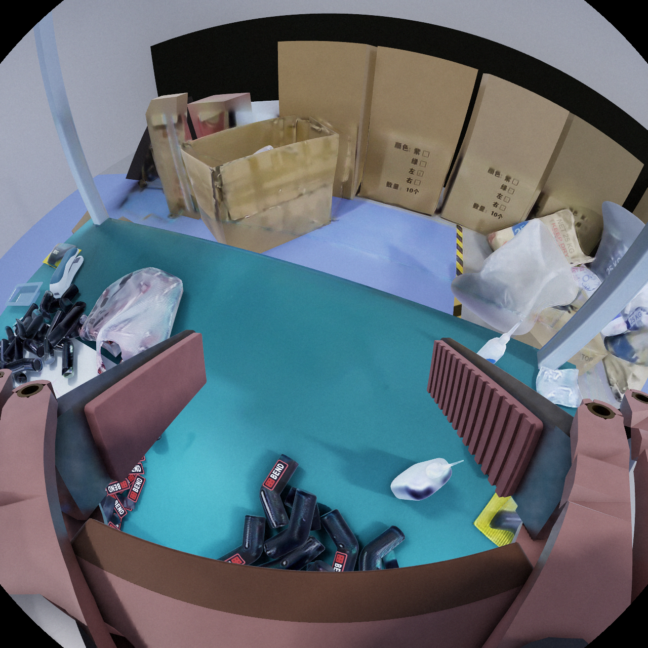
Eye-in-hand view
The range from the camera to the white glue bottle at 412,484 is 9.1 inches.
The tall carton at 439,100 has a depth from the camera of 49.9 inches.
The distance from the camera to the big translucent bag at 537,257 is 34.0 inches.
